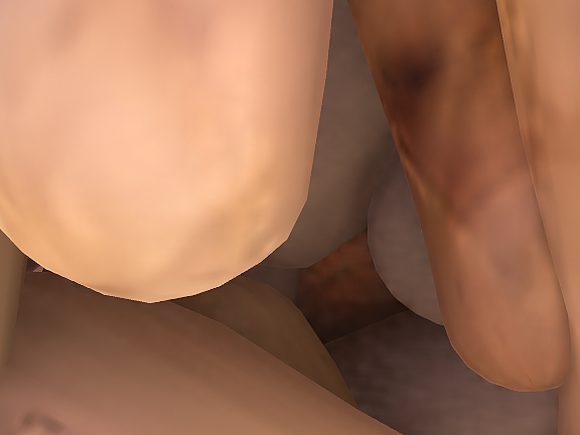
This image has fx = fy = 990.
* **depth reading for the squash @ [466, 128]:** 0.334 meters
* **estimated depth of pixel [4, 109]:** 0.260 meters
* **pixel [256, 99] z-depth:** 0.253 meters
